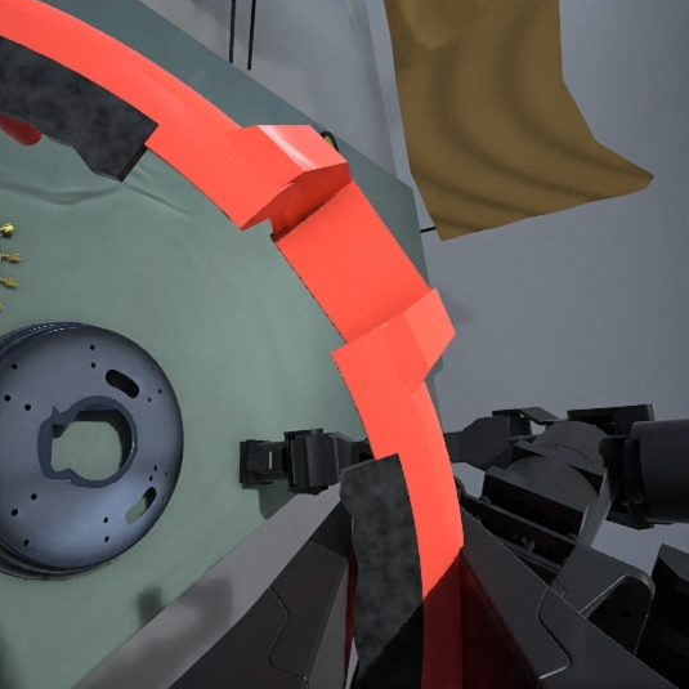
Question: Is the red plastic ring at (294, 186) farther from the camera than the dark metallic disc at (68, 500), or is it the other way around?
Answer: the dark metallic disc

Question: Need depth of the wire harness at (10, 281) from the camera. A rough figure will do. Say it as you would aloud.
Answer: forty-four centimetres

Question: Would you say the spot at pixel (663, 627) lies more than 10 centimetres from where the camera is?
Answer: yes

Question: which is nearer, the spot at pixel (285, 370) or the spot at pixel (129, 215)
Answer: the spot at pixel (129, 215)

